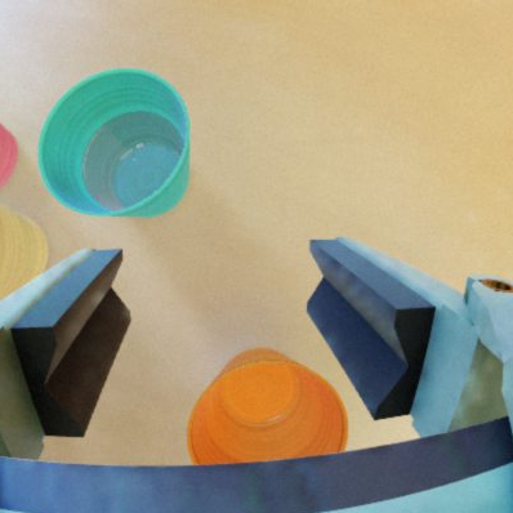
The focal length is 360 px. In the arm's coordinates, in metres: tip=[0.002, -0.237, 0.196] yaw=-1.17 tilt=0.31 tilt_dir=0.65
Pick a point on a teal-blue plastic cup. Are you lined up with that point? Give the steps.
Teal-blue plastic cup: pixel (98, 138)
Going straight down, the gripper lands at: (228, 274)
Offset right in the image: about -0.071 m
Offset up in the image: about 0.087 m
Image right, in the arm's axes = (cos(yaw), sin(yaw)) = (cos(-1.17), sin(-1.17)) = (0.390, -0.921)
Image up, in the arm's axes = (-sin(yaw), cos(yaw)) = (0.921, 0.390)
Move = offset right * image right + offset up * image up = -0.071 * (0.390, -0.921) + 0.087 * (0.921, 0.390) = (0.052, 0.099) m
Target = tip + move = (0.002, -0.237) + (0.052, 0.099) = (0.054, -0.138) m
Length of the move = sqrt(0.052^2 + 0.099^2) = 0.112 m
Lined up (within 0.02 m)? 0.112 >= 0.02, so no
